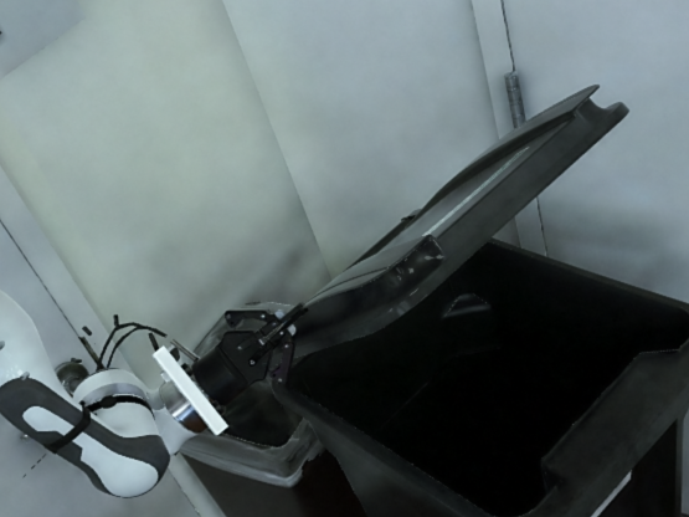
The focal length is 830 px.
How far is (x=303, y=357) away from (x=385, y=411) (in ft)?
0.862

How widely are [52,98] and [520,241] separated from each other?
90.1 cm

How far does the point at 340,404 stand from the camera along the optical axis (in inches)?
58.16

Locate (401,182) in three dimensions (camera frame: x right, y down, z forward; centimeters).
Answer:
(11.4, -15.4, 173.6)

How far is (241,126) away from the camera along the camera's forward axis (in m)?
1.771

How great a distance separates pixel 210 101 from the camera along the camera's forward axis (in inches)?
66.53

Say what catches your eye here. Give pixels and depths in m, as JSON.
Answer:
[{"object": "black bin", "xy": [489, 429], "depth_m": 1.789}]

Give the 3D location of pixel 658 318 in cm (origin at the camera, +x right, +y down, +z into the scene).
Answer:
(46.5, 9.2, 128.2)

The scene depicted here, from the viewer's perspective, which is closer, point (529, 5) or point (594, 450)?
point (594, 450)

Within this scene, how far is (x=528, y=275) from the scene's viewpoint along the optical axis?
4.757ft

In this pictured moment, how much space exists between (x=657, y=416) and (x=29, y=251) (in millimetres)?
1011

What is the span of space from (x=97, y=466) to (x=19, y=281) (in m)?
0.529

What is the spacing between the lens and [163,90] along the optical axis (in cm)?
158.8

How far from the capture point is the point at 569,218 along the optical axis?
154.2 centimetres

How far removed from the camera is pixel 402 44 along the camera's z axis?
150.8 centimetres

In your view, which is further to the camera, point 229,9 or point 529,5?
point 229,9

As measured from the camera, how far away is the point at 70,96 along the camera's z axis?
1424mm

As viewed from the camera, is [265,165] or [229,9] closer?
[229,9]
